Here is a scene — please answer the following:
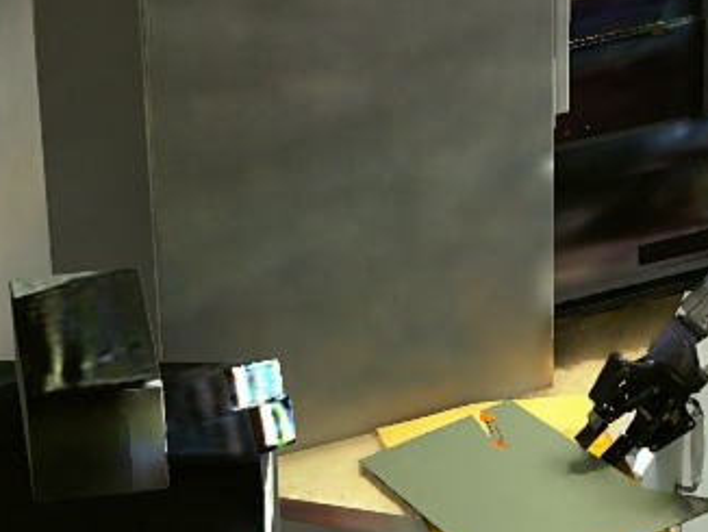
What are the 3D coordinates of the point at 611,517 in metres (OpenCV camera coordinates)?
(0.271, 0.266, 4.142)

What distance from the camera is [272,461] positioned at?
156.85 inches

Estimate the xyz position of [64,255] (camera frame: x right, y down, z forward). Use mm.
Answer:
(-327, -12, 4447)

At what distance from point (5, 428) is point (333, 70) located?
1.701ft

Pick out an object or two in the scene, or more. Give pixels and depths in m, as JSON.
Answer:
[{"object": "thin rectangular board", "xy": [441, 472], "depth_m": 4.230}]

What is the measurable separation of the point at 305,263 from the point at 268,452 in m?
0.315

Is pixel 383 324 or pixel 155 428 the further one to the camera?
pixel 383 324

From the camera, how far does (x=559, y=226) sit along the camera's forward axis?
4.338 m

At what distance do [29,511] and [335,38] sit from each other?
59.2 cm

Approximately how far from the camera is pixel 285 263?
4.168 m

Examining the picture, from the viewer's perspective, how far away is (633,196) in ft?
14.301

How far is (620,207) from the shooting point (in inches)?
171.61

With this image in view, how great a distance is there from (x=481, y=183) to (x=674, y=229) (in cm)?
29.3

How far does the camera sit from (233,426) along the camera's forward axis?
3.889 metres

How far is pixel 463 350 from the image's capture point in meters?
4.317

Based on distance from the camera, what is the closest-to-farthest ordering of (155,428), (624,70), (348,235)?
(155,428), (348,235), (624,70)

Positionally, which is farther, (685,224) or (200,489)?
(685,224)

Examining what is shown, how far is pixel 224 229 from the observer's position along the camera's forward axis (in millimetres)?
4116
